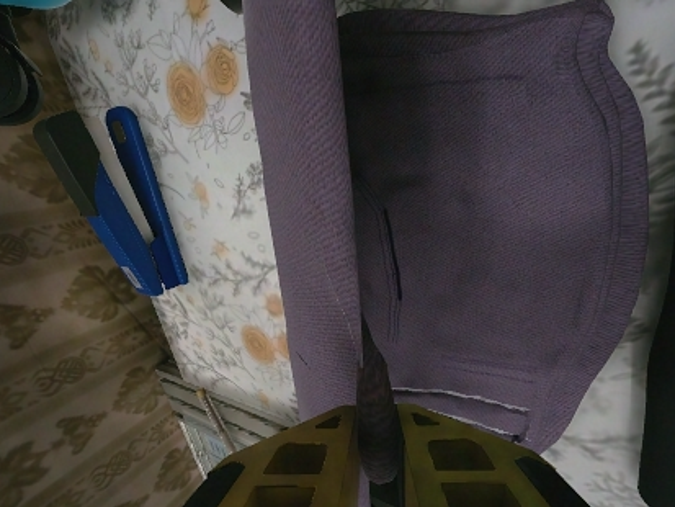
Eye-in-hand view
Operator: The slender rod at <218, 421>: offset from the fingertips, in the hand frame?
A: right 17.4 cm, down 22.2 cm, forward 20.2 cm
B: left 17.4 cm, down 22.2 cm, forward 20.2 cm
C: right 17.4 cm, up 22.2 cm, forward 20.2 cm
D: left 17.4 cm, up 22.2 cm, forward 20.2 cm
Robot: B
